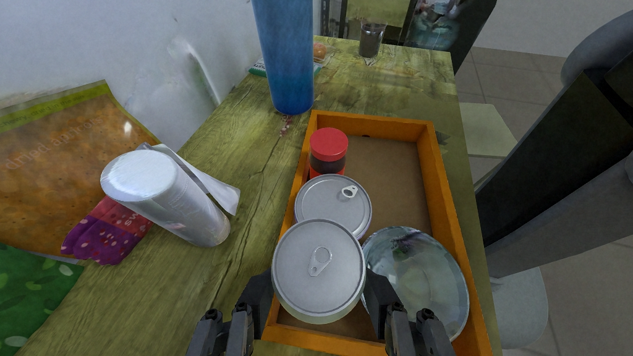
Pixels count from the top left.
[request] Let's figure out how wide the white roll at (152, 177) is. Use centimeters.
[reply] Approximately 7.8 centimeters.
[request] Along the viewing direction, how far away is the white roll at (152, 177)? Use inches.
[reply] Approximately 7.9 inches.
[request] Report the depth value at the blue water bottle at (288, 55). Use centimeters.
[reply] Approximately 37.1 centimeters.
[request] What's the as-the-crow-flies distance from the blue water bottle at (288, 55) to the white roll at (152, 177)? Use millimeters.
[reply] Approximately 304 millimeters.
